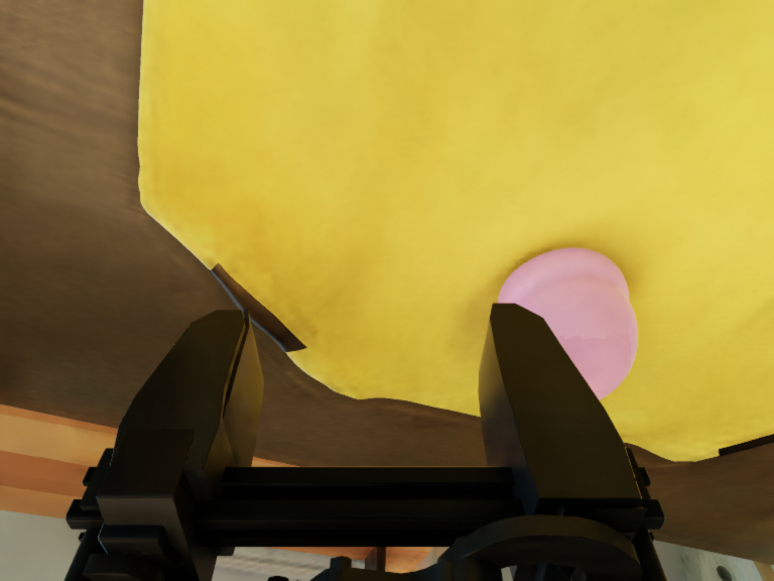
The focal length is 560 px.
Point x=187, y=182 lies roughly 69 mm from the fingertips.
Point x=441, y=395 lies roughly 103 mm from the fingertips.
Point x=719, y=33 lies roughly 112 mm from the fingertips.
